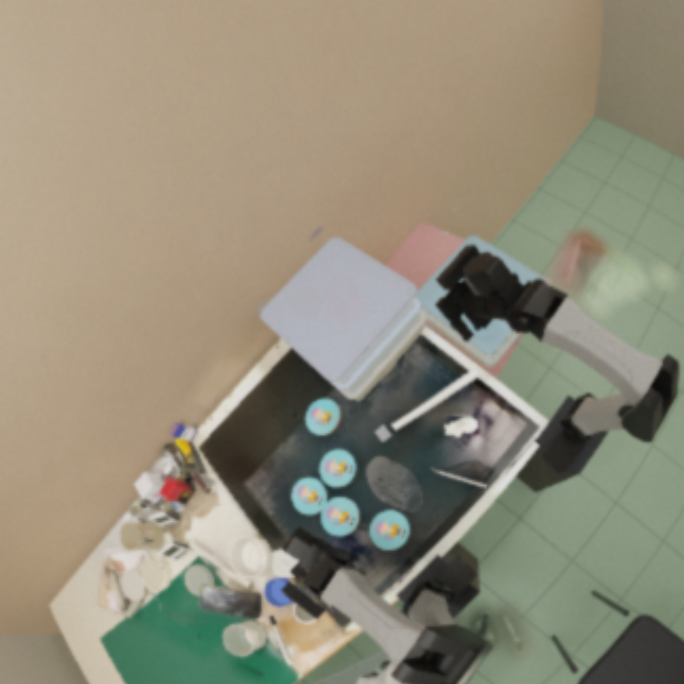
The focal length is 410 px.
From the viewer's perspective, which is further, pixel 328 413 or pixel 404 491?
pixel 328 413

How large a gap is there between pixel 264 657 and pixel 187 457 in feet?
2.063

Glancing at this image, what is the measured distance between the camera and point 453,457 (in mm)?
947

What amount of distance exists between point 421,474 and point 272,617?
1.807 ft

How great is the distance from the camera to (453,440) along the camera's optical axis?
963 mm

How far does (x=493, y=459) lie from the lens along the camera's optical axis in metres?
0.913

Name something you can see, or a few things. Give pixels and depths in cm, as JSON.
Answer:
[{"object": "chair", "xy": [646, 670], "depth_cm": 73.5}, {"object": "thin green cutting mat", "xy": [171, 657], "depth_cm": 93.4}]

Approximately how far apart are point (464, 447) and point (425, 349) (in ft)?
0.915

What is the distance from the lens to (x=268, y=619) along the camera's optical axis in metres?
0.915

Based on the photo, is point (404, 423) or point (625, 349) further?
point (404, 423)

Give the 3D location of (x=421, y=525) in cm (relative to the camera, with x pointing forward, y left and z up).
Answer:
(90.3, -18.7, -43.5)

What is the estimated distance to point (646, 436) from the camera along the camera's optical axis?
0.501 meters

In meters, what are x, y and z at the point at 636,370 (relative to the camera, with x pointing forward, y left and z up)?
(0.475, -0.408, -0.042)

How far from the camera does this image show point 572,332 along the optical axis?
1.744 feet

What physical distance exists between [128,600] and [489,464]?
1178 mm

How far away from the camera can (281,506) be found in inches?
40.38

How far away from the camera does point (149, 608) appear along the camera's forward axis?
1020 mm
